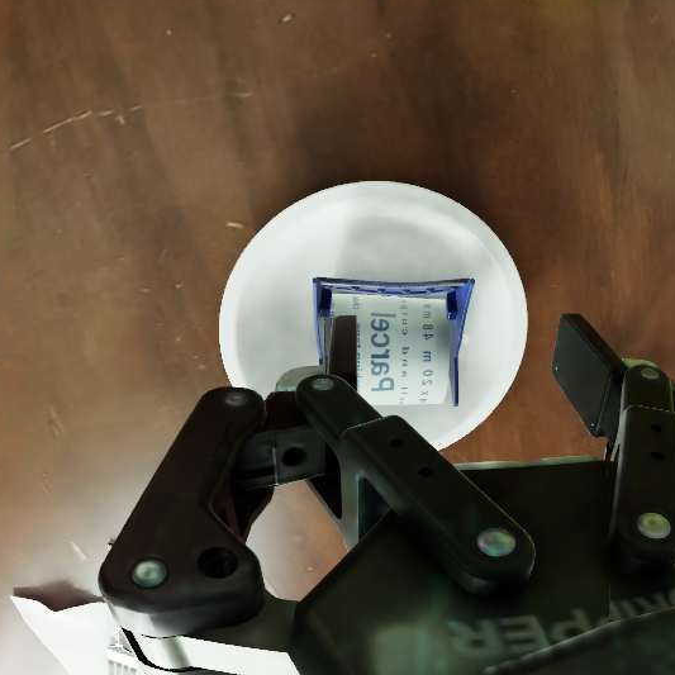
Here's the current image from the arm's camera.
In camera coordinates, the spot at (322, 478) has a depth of 126 millimetres.
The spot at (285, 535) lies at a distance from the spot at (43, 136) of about 267 millimetres.
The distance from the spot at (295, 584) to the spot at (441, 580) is 316 millimetres.
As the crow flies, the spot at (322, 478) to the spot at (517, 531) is 59 millimetres.
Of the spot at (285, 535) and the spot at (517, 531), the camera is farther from the spot at (285, 535).
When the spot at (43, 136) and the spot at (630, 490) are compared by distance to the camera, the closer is the spot at (630, 490).
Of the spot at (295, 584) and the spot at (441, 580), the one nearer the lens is the spot at (441, 580).
